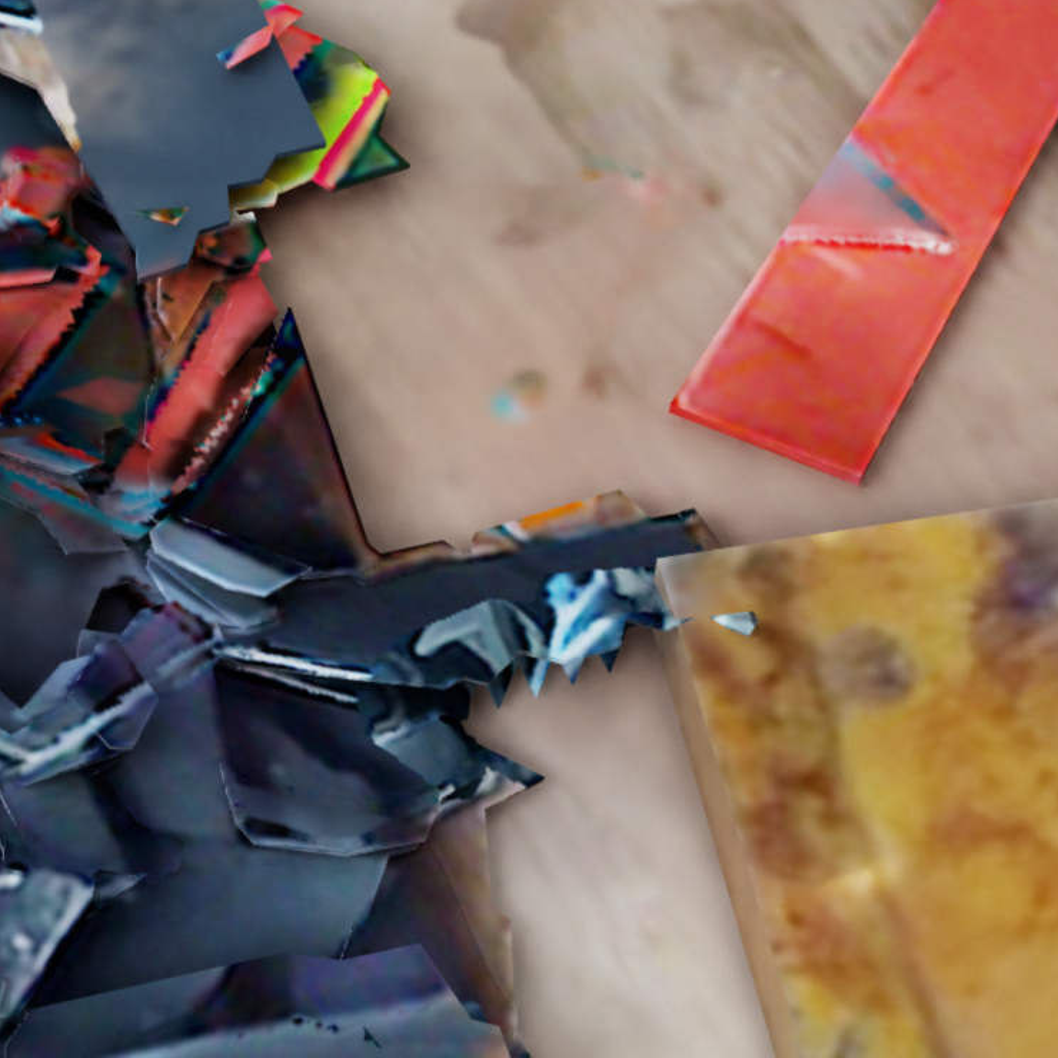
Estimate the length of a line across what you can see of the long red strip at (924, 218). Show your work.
Actual size ≈ 2.3 cm
Edge pixels: (827, 165), (984, 251)
Apparent size = sqrt((984 - 827)^2 + (251 - 165)^2) = 179 px
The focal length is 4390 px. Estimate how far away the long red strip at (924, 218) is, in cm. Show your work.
Distance = focal length * actual size / apparent size = 4390 * 2.3 / 179 = 56.4 cm
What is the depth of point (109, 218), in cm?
54.4
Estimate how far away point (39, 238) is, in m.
0.527
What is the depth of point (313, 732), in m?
0.496
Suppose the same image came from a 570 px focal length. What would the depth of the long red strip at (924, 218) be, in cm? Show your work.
Distance = focal length * actual size / apparent size = 570 * 2.3 / 179 = 7.3 cm
